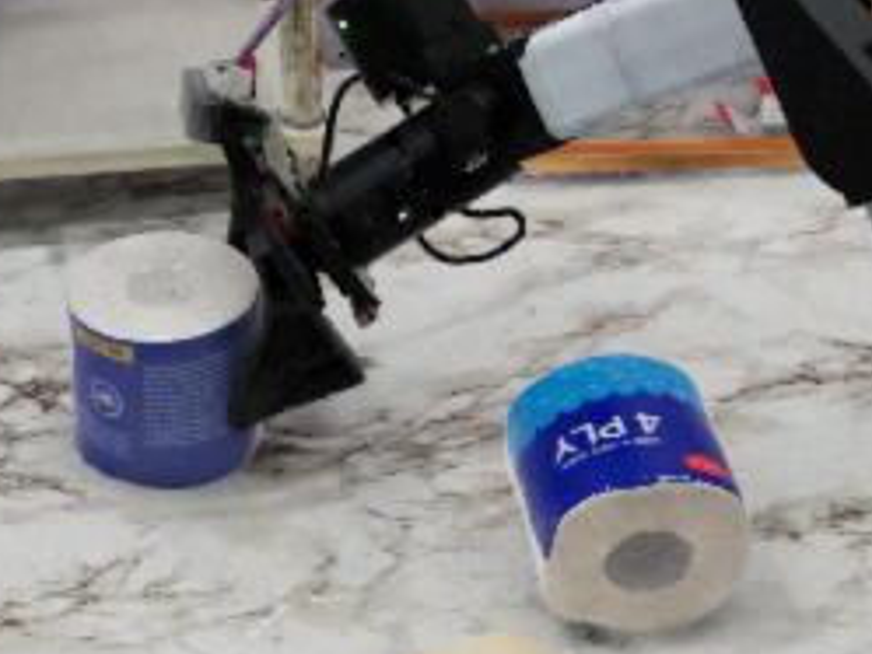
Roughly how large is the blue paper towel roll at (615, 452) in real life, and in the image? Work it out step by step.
Real size ≈ 14.7 cm
Edge pixels: (588, 356), (667, 629)
Size in the image = √((667 − 588)² + (629 − 356)²) = 284 px
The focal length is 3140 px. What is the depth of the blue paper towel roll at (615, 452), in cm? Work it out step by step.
Distance = focal length × real size ÷ size in the image = 3140 × 14.7 ÷ 284 = 162.5 cm
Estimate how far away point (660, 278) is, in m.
1.871
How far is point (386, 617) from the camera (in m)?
1.633
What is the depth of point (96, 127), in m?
1.880
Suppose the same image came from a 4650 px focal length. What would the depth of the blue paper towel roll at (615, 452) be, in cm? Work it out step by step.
Distance = focal length × real size ÷ size in the image = 4650 × 14.7 ÷ 284 = 240.7 cm
